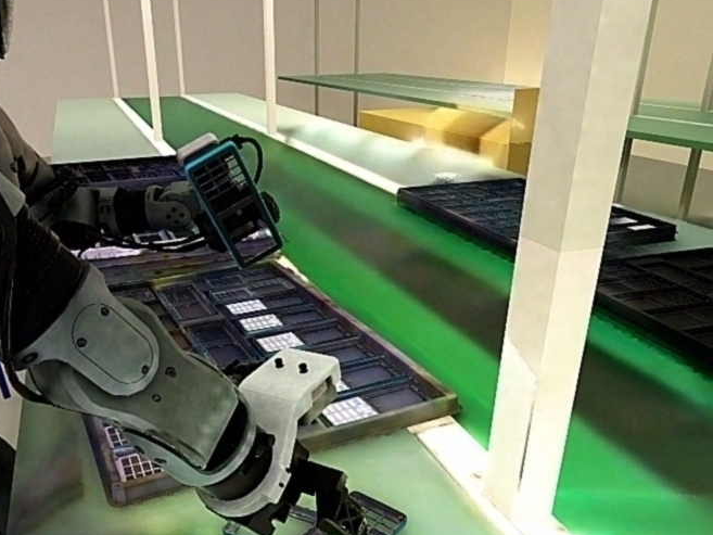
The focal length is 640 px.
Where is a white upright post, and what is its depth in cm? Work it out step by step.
Location: (546, 308)
Edges: (498, 377), (576, 388)
Size in pixels = sqrt((576 - 498)**2 + (388 - 377)**2) = 79 px
True size ~ 5.9 cm
Distance = focal length * true size / size in pixels = 640 * 5.9 / 79 = 47.8 cm
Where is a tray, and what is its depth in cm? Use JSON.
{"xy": [152, 265], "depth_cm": 109.5}
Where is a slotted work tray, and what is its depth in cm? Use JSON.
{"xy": [406, 400], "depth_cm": 71.7}
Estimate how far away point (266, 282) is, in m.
1.059
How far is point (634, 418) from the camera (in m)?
0.694
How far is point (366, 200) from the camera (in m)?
1.649
